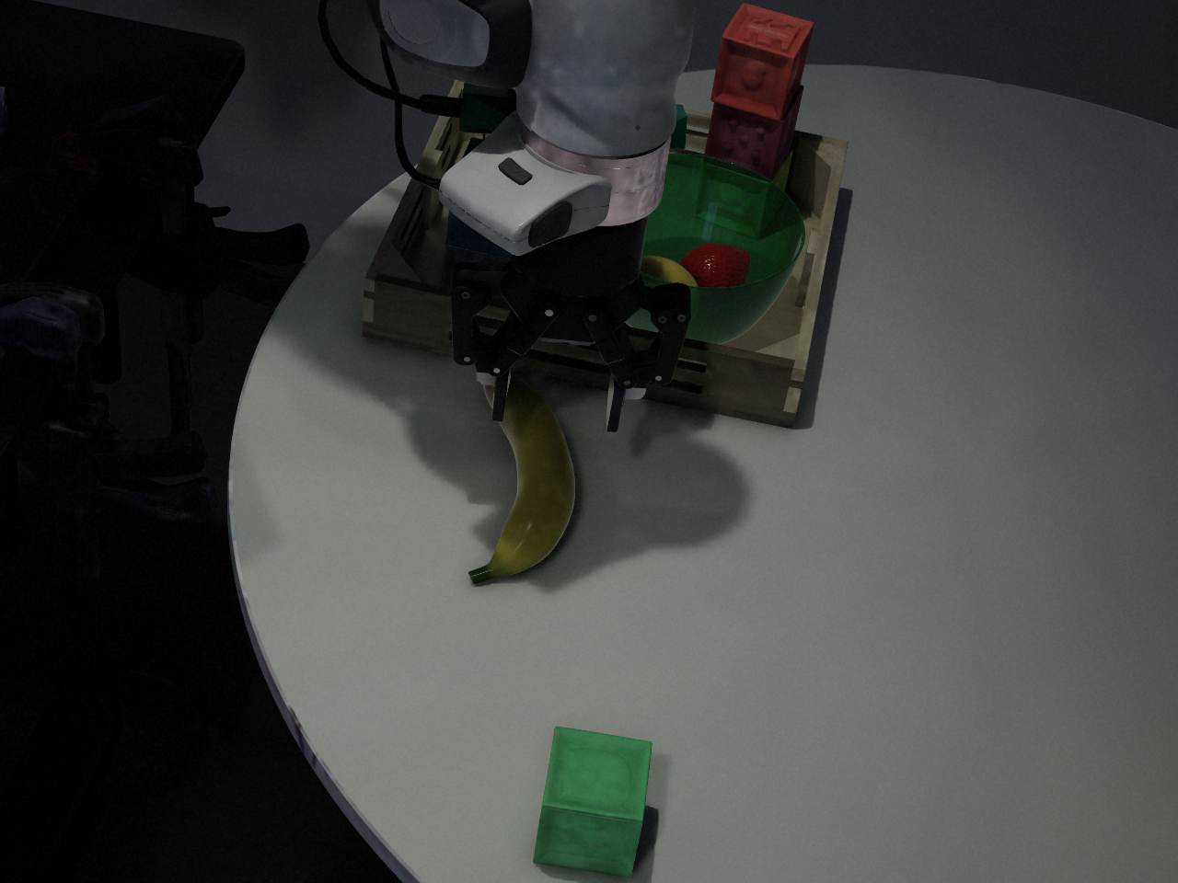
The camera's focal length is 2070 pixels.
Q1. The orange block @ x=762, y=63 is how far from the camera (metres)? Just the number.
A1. 1.45

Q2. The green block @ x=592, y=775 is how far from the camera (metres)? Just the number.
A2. 1.10

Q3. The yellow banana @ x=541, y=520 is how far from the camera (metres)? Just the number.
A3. 1.26

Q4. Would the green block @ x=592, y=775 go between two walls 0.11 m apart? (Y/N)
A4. Y.

